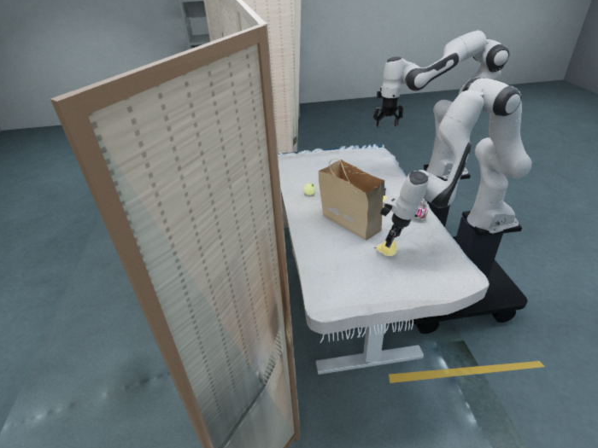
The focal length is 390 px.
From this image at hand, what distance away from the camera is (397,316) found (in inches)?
58.58

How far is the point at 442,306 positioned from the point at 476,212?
1.823ft

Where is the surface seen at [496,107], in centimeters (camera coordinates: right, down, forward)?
(69.4, -41.0, 138.7)

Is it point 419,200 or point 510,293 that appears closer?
point 419,200

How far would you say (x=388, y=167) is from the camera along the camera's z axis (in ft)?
7.73

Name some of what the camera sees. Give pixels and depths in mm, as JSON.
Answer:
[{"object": "brown paper bag", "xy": [356, 197], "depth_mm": 1694}]

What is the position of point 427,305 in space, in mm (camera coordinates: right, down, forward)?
(485, 309, 1481)

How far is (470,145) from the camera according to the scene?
1427 mm

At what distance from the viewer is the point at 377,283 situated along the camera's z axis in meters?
1.58

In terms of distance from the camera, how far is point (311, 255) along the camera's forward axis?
5.688 feet

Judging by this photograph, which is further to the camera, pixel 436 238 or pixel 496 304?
pixel 496 304

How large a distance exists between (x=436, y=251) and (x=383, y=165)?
809 mm

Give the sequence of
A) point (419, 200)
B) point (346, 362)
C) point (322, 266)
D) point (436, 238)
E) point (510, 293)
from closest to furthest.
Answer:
1. point (419, 200)
2. point (322, 266)
3. point (436, 238)
4. point (346, 362)
5. point (510, 293)

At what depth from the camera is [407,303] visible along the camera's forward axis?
1488 mm

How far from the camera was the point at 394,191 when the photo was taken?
7.008 ft

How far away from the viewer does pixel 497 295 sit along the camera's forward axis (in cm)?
225.8

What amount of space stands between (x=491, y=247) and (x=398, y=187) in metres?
0.57

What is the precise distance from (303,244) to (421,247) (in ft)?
1.72
